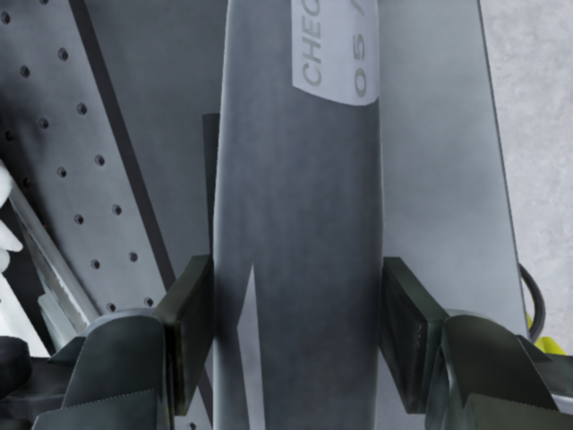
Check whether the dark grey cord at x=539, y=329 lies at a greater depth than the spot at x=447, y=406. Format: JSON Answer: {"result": true}
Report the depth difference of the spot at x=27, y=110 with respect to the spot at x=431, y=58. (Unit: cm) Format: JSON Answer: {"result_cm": 4.5}
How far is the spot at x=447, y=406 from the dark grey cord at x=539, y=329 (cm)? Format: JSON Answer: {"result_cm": 19.9}
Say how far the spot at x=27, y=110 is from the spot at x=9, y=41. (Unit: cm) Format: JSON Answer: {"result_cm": 3.3}
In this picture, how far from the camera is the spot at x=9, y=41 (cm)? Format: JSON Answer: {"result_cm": 18.3}
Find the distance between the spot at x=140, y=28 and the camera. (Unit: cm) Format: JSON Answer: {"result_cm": 17.5}
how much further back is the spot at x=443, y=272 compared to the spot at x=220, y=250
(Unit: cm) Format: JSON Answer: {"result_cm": 7.3}
